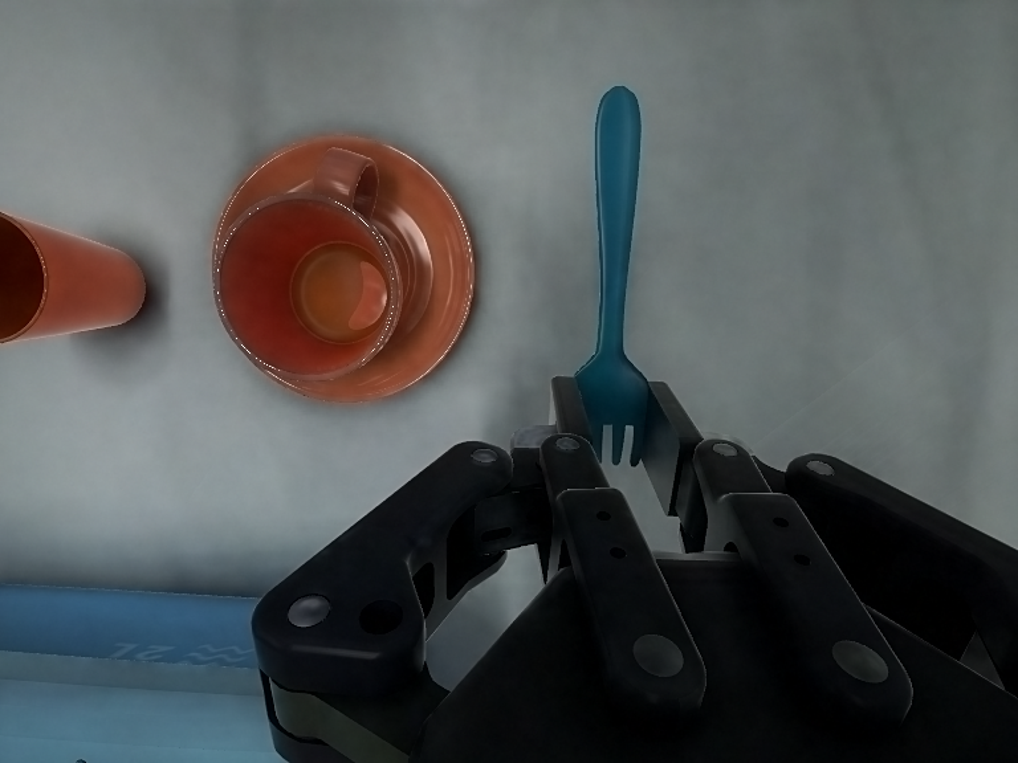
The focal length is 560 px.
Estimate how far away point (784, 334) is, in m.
0.22
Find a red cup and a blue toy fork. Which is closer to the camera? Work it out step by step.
Red cup: pixel (280, 306), depth ≈ 21.0 cm
Blue toy fork: pixel (613, 395), depth ≈ 16.1 cm
Compare the depths: 16.1 < 21.0
Closer to the camera: blue toy fork
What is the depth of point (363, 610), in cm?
7.8
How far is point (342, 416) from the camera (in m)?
0.23
